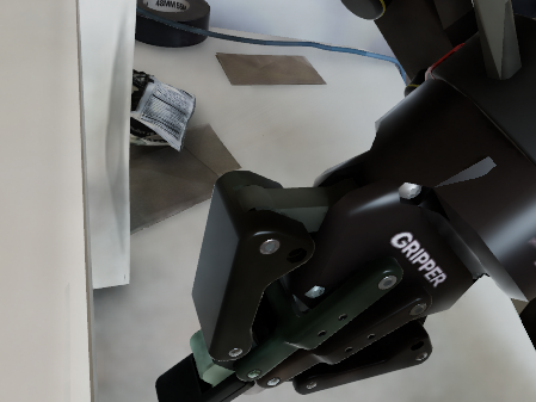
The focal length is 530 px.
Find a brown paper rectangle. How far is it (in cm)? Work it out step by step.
Location: (241, 66)
Endpoints: (222, 68), (317, 72)
Size in pixels = √((317 − 222)² + (72 − 68)²) = 95 px
Physical size ≈ 16.7 cm
Depth = focal length × physical size / size in pixels = 530 × 16.7 / 95 = 93.2 cm
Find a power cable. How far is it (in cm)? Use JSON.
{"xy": [198, 31], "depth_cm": 86.1}
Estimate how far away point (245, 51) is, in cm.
92.8
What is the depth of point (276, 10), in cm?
154.2
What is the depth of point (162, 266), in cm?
52.4
